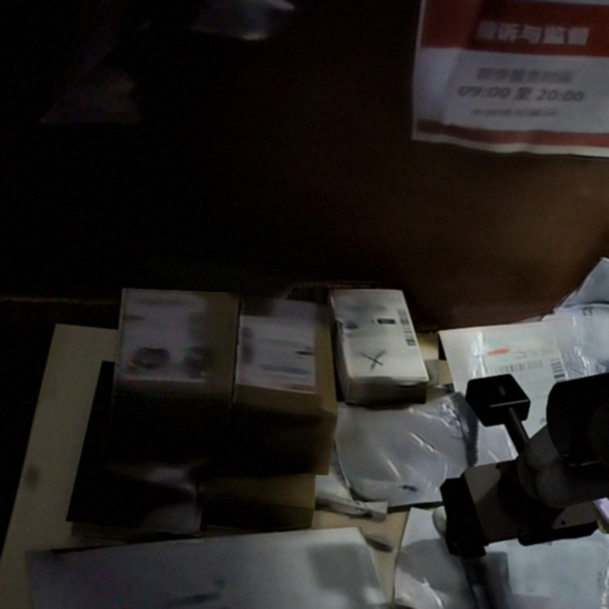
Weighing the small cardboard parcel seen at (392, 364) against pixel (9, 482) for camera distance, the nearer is the small cardboard parcel seen at (392, 364).
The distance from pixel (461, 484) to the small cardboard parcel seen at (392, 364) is twenty-four centimetres.
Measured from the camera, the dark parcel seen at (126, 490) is one hundred fifty-three centimetres away.
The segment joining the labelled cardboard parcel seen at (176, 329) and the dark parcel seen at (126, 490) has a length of sixteen centimetres.
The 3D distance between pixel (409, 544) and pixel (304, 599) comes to thirteen centimetres.
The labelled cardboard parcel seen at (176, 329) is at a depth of one hundred fifty-eight centimetres.
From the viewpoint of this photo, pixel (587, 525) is one hundred forty-two centimetres away.
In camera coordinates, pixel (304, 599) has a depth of one hundred forty-nine centimetres.
